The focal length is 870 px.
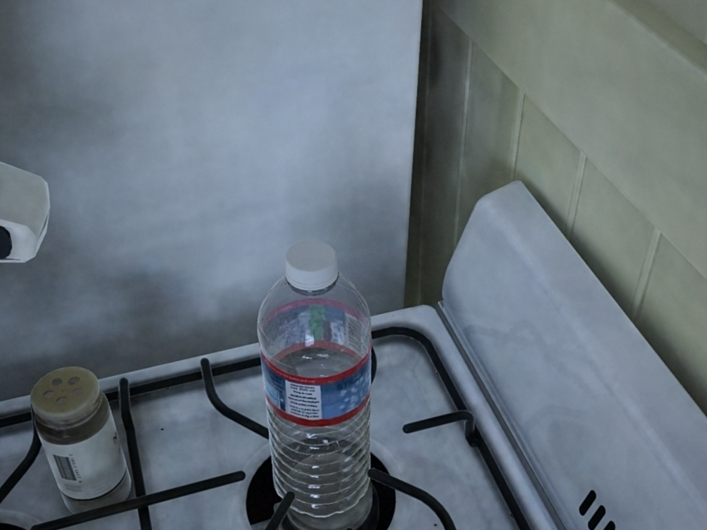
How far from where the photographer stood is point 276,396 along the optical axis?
491 millimetres

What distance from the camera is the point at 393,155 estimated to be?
2.171 feet

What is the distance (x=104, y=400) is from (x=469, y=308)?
0.881 feet

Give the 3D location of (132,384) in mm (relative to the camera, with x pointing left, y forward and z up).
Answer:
(163, 637, -88)

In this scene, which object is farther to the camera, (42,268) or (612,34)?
(42,268)

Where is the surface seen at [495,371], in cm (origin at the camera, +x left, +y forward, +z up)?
(-10.1, 61.3, -7.5)

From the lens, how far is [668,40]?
0.437 meters

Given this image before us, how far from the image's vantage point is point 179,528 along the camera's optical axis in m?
0.575

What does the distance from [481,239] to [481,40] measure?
14.4cm

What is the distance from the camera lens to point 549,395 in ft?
1.824

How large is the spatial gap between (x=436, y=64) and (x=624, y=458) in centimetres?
40.5

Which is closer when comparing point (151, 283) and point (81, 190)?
point (81, 190)

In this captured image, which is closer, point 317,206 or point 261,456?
point 261,456

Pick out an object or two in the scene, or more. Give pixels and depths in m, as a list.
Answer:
- stove grate [153, 499]: 0.532 m
- spice shaker [85, 437]: 0.530 m
- clear water bottle [305, 456]: 0.515 m

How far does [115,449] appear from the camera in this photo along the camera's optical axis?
560 millimetres

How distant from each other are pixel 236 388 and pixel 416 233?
34.6 centimetres

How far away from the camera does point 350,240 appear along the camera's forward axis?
0.703m

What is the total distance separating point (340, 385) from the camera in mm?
477
